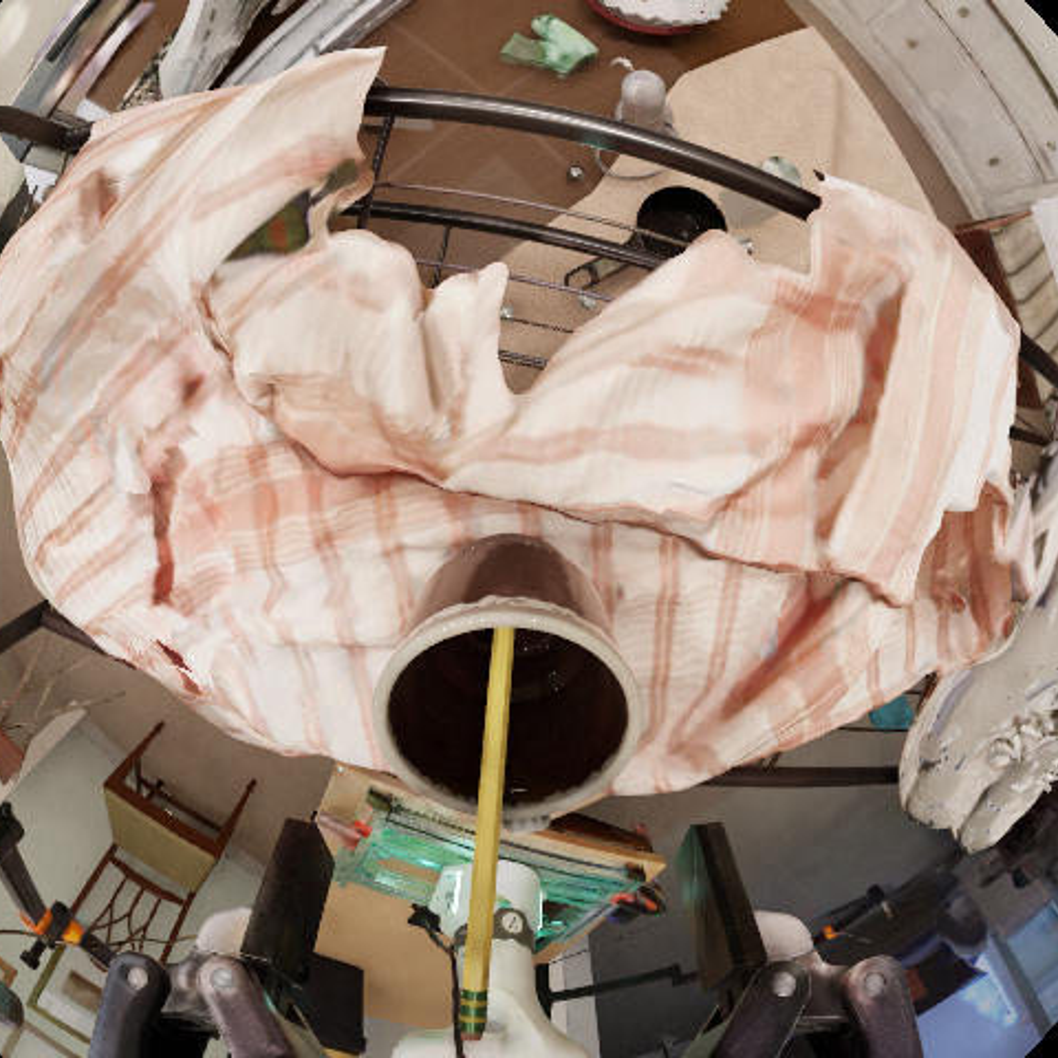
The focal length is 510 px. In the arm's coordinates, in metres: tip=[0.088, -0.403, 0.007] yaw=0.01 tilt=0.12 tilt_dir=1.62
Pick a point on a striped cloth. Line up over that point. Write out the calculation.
Striped cloth: pixel (739, 419)
Spot straight below the gripper: (507, 694)
Gap right in the image: about 0.079 m
Gap up in the image: about 0.088 m
Image right, in the arm's axes = (cos(yaw), sin(yaw)) = (cos(0.01), sin(0.01)) = (1.000, 0.010)
Image up, in the arm's axes = (-sin(yaw), cos(yaw)) = (-0.010, 1.000)
Move = gap right * image right + gap up * image up = 0.079 * (1.000, 0.010) + 0.088 * (-0.010, 1.000) = (0.078, 0.089) m
Target = tip + move = (0.088, -0.403) + (0.078, 0.089) = (0.166, -0.314) m
Distance to move = sqrt(0.078^2 + 0.089^2) = 0.118 m
Already lined up (within 0.02 m)? 0.118 >= 0.02, so no
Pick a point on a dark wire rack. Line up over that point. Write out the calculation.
Dark wire rack: pixel (761, 184)
Spot straight below the gripper: (507, 694)
Gap right in the image: about 0.101 m
Gap up in the image: about 0.187 m
Image right, in the arm's axes = (cos(yaw), sin(yaw)) = (cos(0.01), sin(0.01)) = (1.000, 0.010)
Image up, in the arm's axes = (-sin(yaw), cos(yaw)) = (-0.010, 1.000)
Move = gap right * image right + gap up * image up = 0.101 * (1.000, 0.010) + 0.187 * (-0.010, 1.000) = (0.099, 0.188) m
Target = tip + move = (0.088, -0.403) + (0.099, 0.188) = (0.187, -0.215) m
Distance to move = sqrt(0.099^2 + 0.188^2) = 0.212 m
Already lined up (within 0.02 m)? 0.212 >= 0.02, so no
